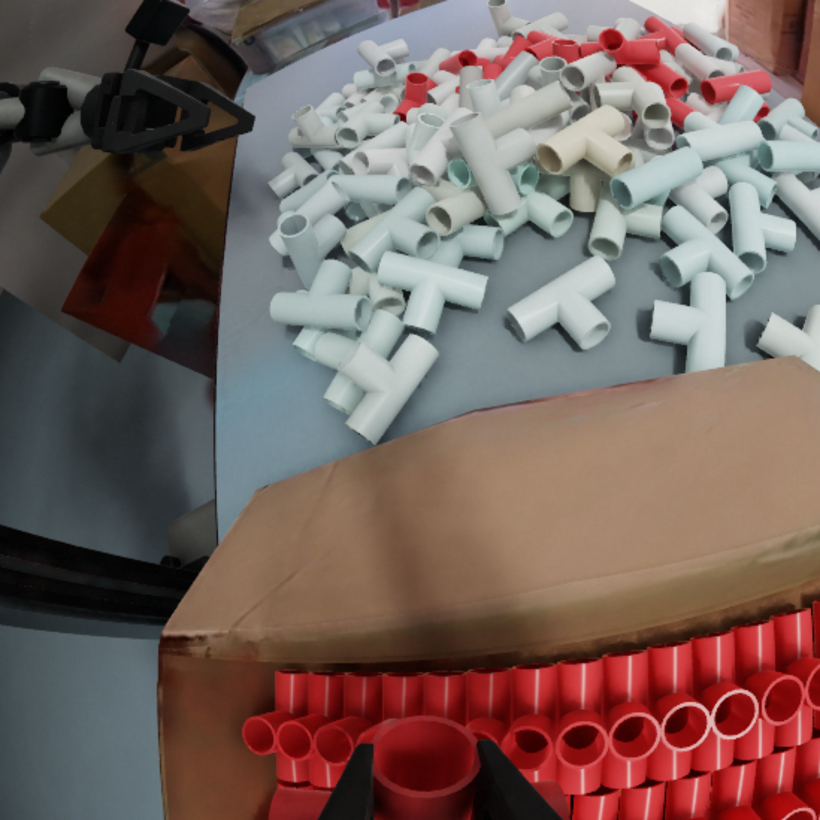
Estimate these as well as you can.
distance from camera to the white tee near (401, 272)?
1. 11.8 inches
2. 6.7 inches
3. 2.1 inches
4. 3.8 inches
Answer:
1
distance from camera to the red tee near (625, 672)?
1. 25.1 inches
2. 13.3 inches
3. 7.1 inches
Answer:
3
to reach the red tee near (625, 672) do the jaws go right?
1. No
2. Yes
Answer:
2
